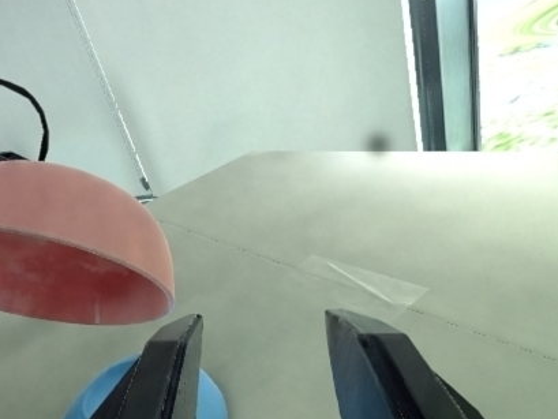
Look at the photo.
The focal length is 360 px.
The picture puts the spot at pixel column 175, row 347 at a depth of 68 mm.
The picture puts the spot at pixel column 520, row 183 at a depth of 511 mm.
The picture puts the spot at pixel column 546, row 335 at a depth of 291 mm.
